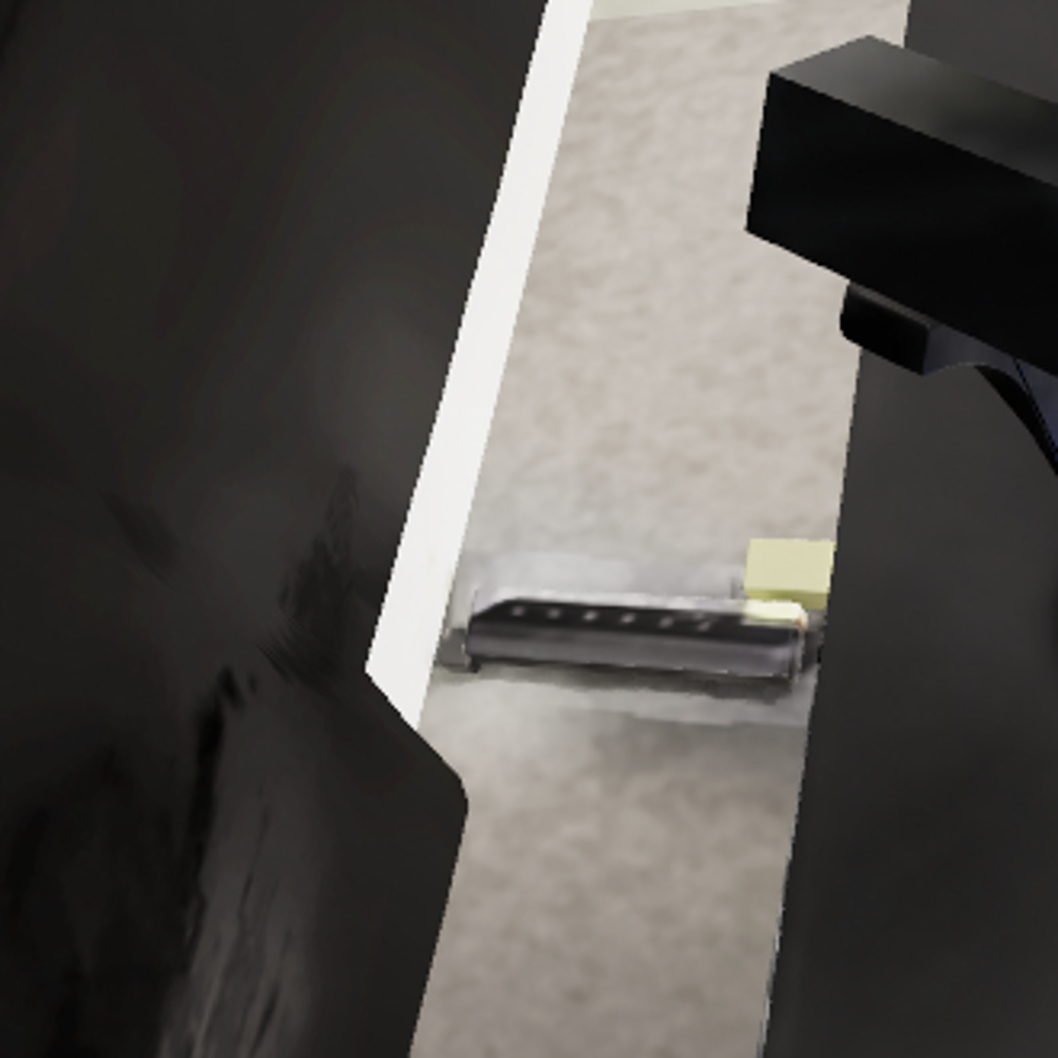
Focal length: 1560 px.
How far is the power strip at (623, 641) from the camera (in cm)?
152.1
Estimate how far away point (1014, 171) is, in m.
0.20
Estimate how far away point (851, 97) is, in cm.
21.8
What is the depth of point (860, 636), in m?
0.44
